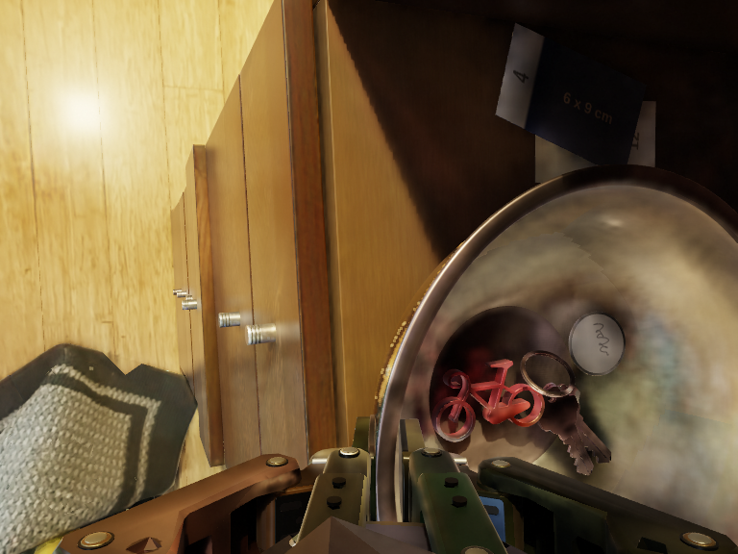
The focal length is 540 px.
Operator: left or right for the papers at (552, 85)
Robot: It's right for the papers at (552, 85).
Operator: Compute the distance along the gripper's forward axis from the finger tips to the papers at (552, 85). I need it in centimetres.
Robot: Close to 11.8 cm.
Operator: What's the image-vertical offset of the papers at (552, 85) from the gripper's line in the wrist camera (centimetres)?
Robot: That's 16.3 cm up, gripper frame.
